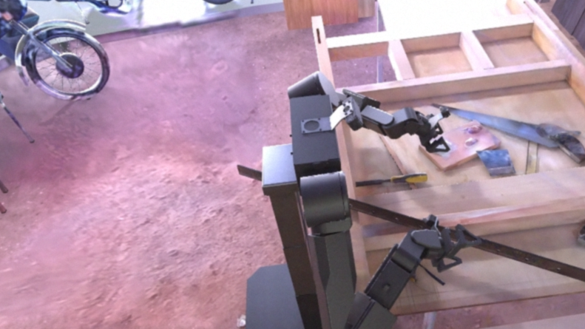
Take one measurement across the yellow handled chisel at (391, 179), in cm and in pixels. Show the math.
Physical span ≈ 25.4 cm
Edges: (355, 182), (427, 177)
Span in pixels = sqrt((427 - 355)^2 + (182 - 177)^2) = 72 px
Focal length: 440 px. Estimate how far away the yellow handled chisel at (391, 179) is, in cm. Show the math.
Distance from the camera = focal length * physical span / span in pixels = 440 * 25.4 / 72 = 155.2 cm
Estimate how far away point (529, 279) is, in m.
1.308
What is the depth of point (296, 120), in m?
1.158
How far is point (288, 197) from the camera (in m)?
1.227
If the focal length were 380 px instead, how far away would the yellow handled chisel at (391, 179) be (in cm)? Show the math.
Distance from the camera = focal length * physical span / span in pixels = 380 * 25.4 / 72 = 134.1 cm
